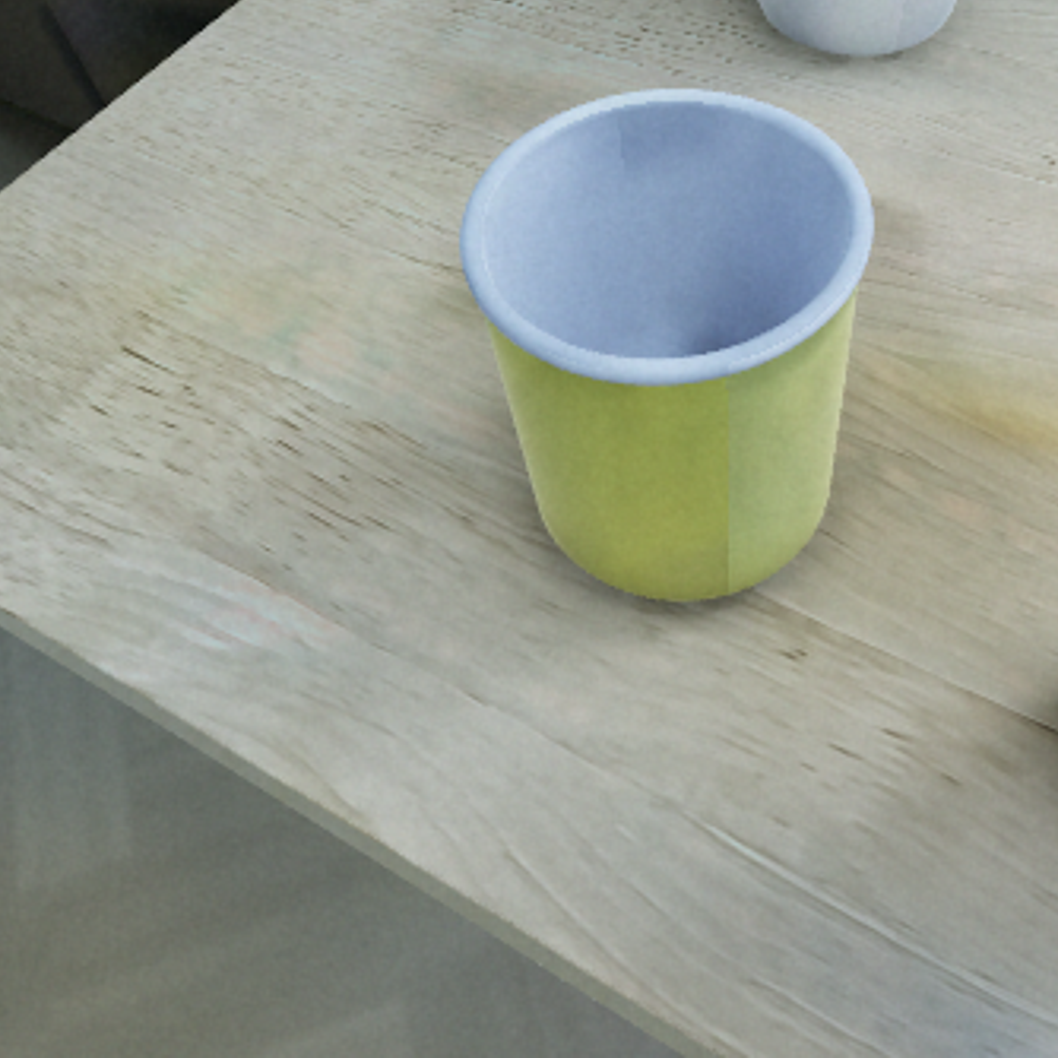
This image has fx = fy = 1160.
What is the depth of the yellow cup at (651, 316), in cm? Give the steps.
Real span ≈ 10.5 cm
Endpoints: (607, 582), (690, 88)
Apparent span = sqrt((690 - 607)^2 + (582 - 88)^2) = 501 px
Depth = focal length * real span / apparent span = 1160 * 10.5 / 501 = 24.3 cm
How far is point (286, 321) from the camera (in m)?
0.320
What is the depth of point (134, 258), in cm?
33.7
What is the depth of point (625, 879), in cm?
22.8
